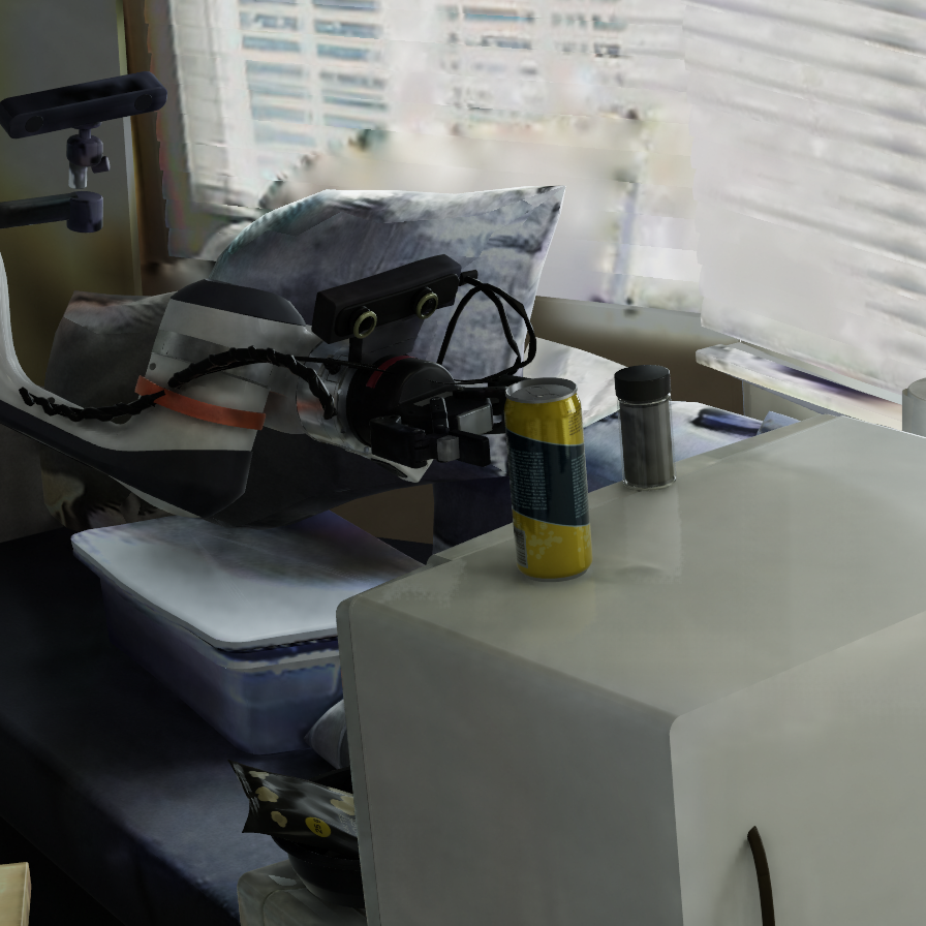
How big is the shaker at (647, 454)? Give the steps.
True size ≈ 7.3 cm
Edge pixels: (643, 401), (650, 489)
Size in the image = √((650 − 643)² + (489 − 401)²) = 88 px
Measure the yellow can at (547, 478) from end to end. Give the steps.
True size ≈ 15.1 cm
Edge pixels: (540, 377), (555, 581)
Size in the image = √((555 − 540)² + (581 − 377)²) = 205 px
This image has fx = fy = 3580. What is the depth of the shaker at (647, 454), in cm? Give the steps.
Distance = focal length × true size / size in the image = 3580 × 7.3 / 88 = 297.0 cm
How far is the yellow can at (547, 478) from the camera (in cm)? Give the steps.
Distance = focal length × true size / size in the image = 3580 × 15.1 / 205 = 263.7 cm
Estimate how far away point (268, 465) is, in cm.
446.0
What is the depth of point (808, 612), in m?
2.554
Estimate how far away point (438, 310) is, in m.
4.292
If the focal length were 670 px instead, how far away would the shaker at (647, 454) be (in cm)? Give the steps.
Distance = focal length × true size / size in the image = 670 × 7.3 / 88 = 55.6 cm
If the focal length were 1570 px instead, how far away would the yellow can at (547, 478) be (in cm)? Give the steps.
Distance = focal length × true size / size in the image = 1570 × 15.1 / 205 = 115.6 cm
